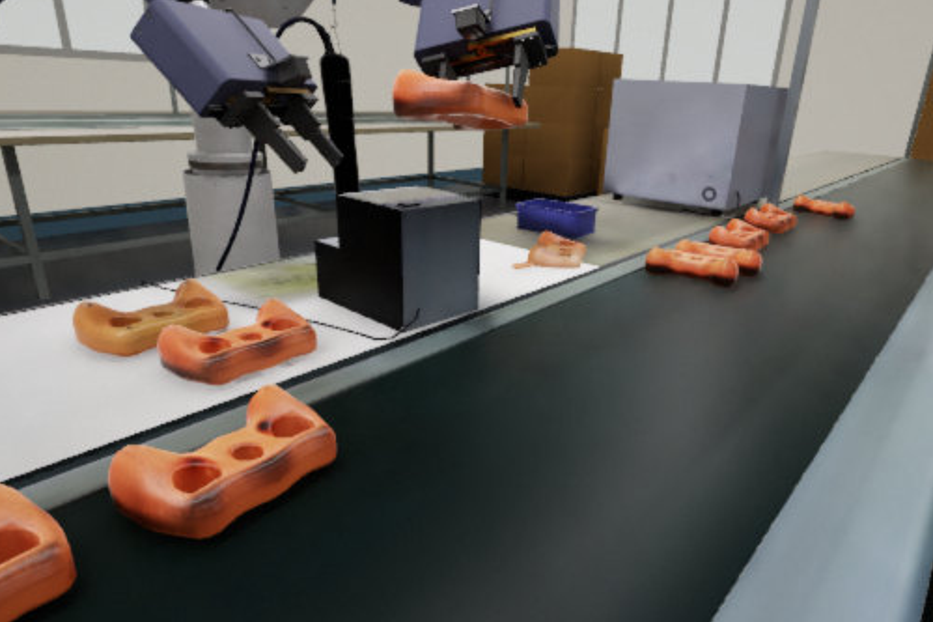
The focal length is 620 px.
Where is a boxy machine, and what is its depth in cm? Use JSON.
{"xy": [433, 240], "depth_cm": 71.5}
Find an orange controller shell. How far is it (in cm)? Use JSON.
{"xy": [122, 333], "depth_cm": 61.6}
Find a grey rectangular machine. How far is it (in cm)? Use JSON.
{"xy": [711, 124], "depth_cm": 143.5}
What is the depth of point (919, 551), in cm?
40.1
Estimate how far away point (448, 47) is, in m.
0.644
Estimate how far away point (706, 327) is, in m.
0.792
